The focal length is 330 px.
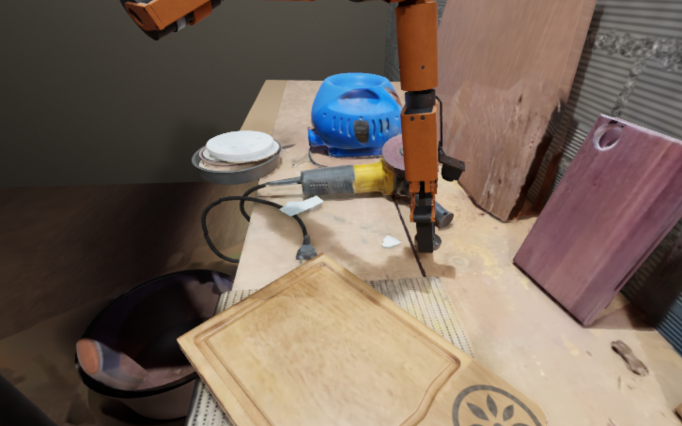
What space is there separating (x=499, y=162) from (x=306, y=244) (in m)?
0.394

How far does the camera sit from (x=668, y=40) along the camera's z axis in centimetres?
38.1

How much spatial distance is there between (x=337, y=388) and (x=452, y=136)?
633 mm

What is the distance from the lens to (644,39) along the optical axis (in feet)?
1.351

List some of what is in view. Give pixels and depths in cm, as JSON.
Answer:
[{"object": "purple board", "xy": [647, 172], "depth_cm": 34.5}, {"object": "light brown wooden board", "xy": [287, 381], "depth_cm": 34.3}, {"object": "round grey tray", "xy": [250, 177], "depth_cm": 75.2}, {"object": "yellow angle grinder", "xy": [393, 174], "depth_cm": 66.0}, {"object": "blue blower", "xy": [356, 108], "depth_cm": 79.6}, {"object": "white disc", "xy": [228, 149], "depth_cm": 77.1}]

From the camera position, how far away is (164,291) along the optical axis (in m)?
1.432

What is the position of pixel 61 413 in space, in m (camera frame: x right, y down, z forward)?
(-0.947, 0.698, 1.221)

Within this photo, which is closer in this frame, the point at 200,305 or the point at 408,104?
the point at 408,104

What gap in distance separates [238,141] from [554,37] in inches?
26.09

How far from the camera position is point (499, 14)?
621 millimetres

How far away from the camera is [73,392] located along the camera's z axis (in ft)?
4.205

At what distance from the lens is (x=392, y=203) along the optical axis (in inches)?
26.68

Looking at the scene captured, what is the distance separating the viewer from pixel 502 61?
23.88 inches

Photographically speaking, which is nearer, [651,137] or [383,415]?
[383,415]

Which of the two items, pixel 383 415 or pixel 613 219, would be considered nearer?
pixel 383 415

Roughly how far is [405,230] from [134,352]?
130.9cm

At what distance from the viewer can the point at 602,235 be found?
0.385m

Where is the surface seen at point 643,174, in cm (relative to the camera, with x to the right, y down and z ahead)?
(35.6, -4.5, 34.8)
